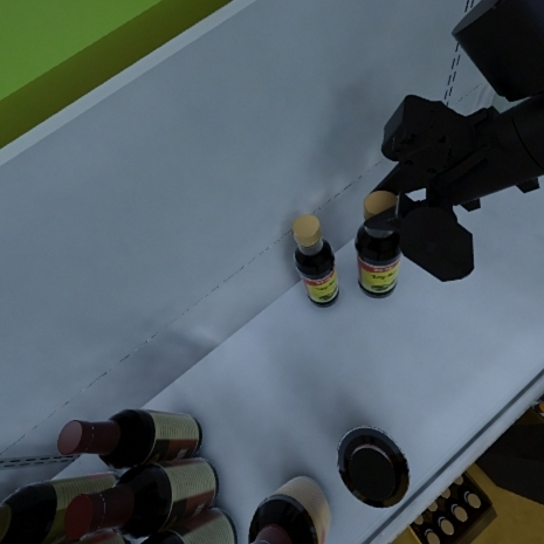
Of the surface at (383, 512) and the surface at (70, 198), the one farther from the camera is the surface at (383, 512).
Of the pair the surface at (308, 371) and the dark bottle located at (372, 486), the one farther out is the surface at (308, 371).
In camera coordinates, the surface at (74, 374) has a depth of 39.9cm.
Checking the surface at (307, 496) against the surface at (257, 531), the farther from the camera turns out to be the surface at (307, 496).
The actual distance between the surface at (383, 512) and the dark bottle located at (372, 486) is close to 24.8cm.
